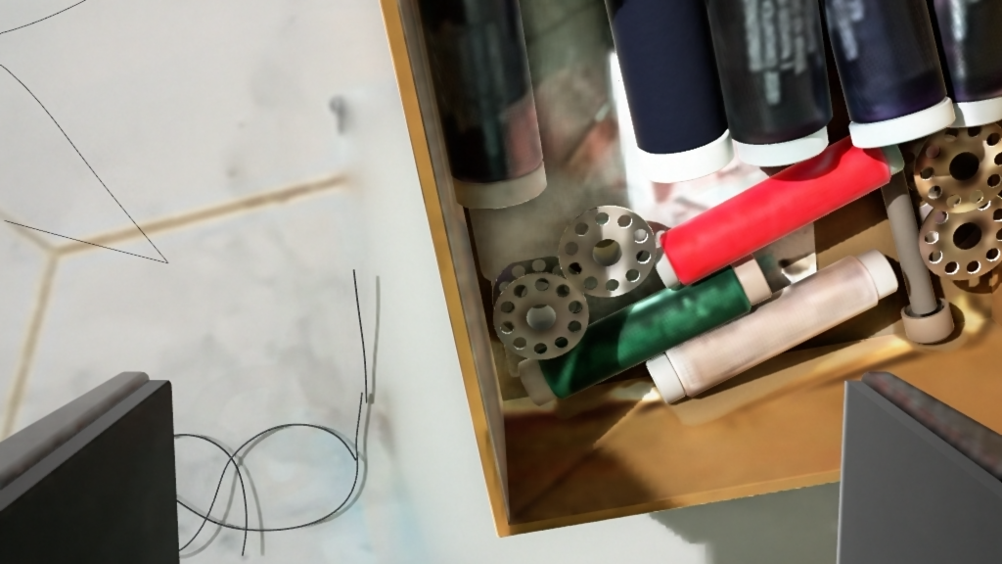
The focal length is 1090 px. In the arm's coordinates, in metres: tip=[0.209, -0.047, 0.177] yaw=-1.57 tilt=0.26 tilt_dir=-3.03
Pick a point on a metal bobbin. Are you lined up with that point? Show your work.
Metal bobbin: at (599, 268)
Where the gripper would land: (490, 220)
Gap right in the image ≈ 0.023 m
Gap up in the image ≈ -0.007 m
Image right, in the arm's axes = (cos(yaw), sin(yaw)) = (cos(-1.57), sin(-1.57)) = (0.001, -1.000)
Image up, in the arm's axes = (-sin(yaw), cos(yaw)) = (1.000, 0.001)
Move = gap right * image right + gap up * image up = 0.023 * (0.001, -1.000) + (-0.007) * (1.000, 0.001) = (-0.007, -0.023) m
Target = tip + move = (0.209, -0.047) + (-0.007, -0.023) = (0.202, -0.070) m
Distance to move = sqrt((-0.007)^2 + (-0.023)^2) = 0.024 m
Lined up (within 0.02 m)? 0.024 >= 0.02, so no
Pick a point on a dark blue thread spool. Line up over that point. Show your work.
Dark blue thread spool: at (680, 139)
Where the gripper would land: (490, 220)
Gap right in the image ≈ 0.037 m
Gap up in the image ≈ 0.023 m
Image right, in the arm's axes = (cos(yaw), sin(yaw)) = (cos(-1.57), sin(-1.57)) = (0.001, -1.000)
Image up, in the arm's axes = (-sin(yaw), cos(yaw)) = (1.000, 0.001)
Move = gap right * image right + gap up * image up = 0.037 * (0.001, -1.000) + 0.023 * (1.000, 0.001) = (0.023, -0.037) m
Target = tip + move = (0.209, -0.047) + (0.023, -0.037) = (0.232, -0.084) m
Distance to move = sqrt(0.023^2 + (-0.037)^2) = 0.044 m
Already lined up (within 0.02 m)? 0.044 >= 0.02, so no
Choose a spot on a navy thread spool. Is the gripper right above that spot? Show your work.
Navy thread spool: at (895, 86)
Where the gripper would land: (490, 220)
Gap right in the image ≈ 0.076 m
Gap up in the image ≈ 0.035 m
Image right, in the arm's axes = (cos(yaw), sin(yaw)) = (cos(-1.57), sin(-1.57)) = (0.001, -1.000)
Image up, in the arm's axes = (-sin(yaw), cos(yaw)) = (1.000, 0.001)
Move = gap right * image right + gap up * image up = 0.076 * (0.001, -1.000) + 0.035 * (1.000, 0.001) = (0.035, -0.076) m
Target = tip + move = (0.209, -0.047) + (0.035, -0.076) = (0.244, -0.123) m
Distance to move = sqrt(0.035^2 + (-0.076)^2) = 0.084 m
Lined up (within 0.02 m)? 0.084 >= 0.02, so no
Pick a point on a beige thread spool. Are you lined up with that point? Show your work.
Beige thread spool: at (711, 366)
Where the gripper would land: (490, 220)
Gap right in the image ≈ 0.048 m
Gap up in the image ≈ -0.029 m
Image right, in the arm's axes = (cos(yaw), sin(yaw)) = (cos(-1.57), sin(-1.57)) = (0.001, -1.000)
Image up, in the arm's axes = (-sin(yaw), cos(yaw)) = (1.000, 0.001)
Move = gap right * image right + gap up * image up = 0.048 * (0.001, -1.000) + (-0.029) * (1.000, 0.001) = (-0.029, -0.048) m
Target = tip + move = (0.209, -0.047) + (-0.029, -0.048) = (0.180, -0.095) m
Distance to move = sqrt((-0.029)^2 + (-0.048)^2) = 0.056 m
Lined up (within 0.02 m)? 0.056 >= 0.02, so no
